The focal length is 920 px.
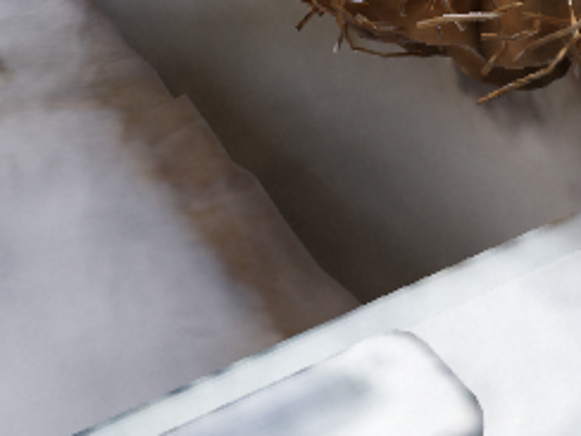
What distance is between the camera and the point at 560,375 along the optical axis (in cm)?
8.1

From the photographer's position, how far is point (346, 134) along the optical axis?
21.8cm

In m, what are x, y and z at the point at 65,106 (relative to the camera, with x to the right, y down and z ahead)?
(-0.091, -0.045, 0.370)

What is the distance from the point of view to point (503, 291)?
0.091 m

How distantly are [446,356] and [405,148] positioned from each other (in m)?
0.108

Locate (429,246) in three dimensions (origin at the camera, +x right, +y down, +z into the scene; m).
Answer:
(0.030, 0.006, 0.197)

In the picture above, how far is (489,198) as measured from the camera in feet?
0.540

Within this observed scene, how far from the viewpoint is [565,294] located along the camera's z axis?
0.292 feet

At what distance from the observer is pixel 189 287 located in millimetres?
268

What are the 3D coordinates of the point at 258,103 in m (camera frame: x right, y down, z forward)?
(-0.010, -0.034, 0.275)

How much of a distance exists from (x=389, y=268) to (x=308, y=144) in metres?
0.043

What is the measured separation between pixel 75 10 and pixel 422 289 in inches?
16.64

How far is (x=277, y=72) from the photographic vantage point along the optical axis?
0.248 meters

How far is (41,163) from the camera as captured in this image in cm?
32.5

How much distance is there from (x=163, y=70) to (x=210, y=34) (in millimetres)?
95

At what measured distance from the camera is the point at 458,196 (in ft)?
0.576
